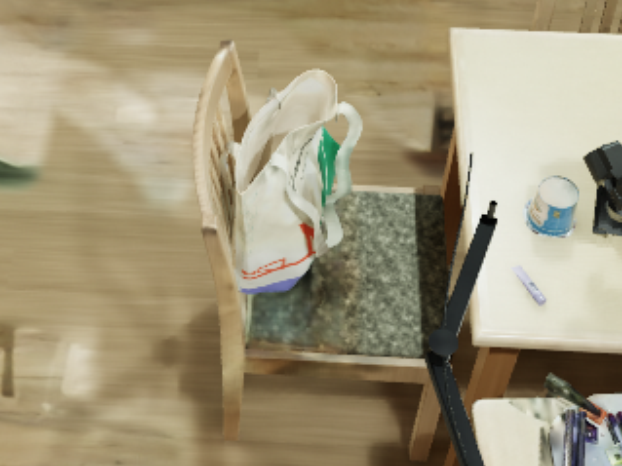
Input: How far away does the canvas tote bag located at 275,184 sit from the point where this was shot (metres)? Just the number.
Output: 2.27
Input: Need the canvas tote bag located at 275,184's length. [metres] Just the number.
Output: 0.46
